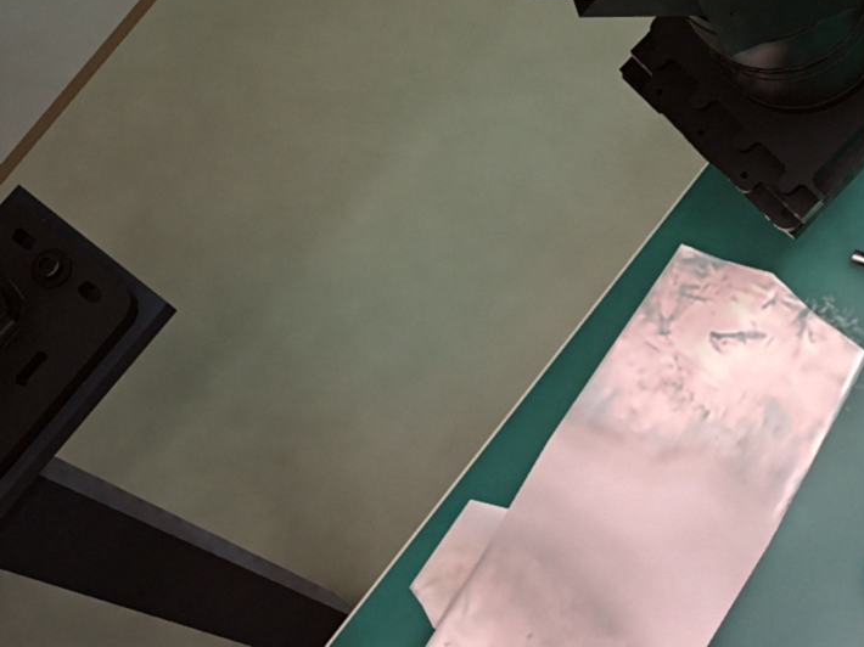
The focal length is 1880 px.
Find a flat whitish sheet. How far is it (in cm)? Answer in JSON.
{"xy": [616, 552], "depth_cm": 68.5}
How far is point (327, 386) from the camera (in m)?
1.475
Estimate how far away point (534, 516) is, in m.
0.692
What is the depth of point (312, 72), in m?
1.560
